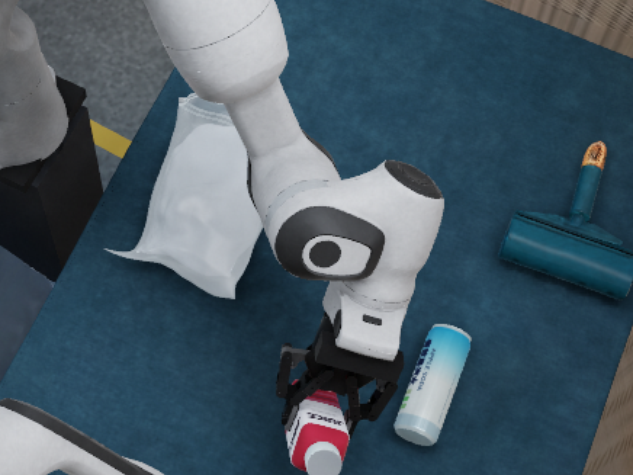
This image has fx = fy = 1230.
the teal lint roller at 545,238 z-depth:
1.62m
range delta the point at 102,403 minus the point at 353,212:
0.31m
shallower of the point at 603,391 and the point at 334,205:
the point at 334,205
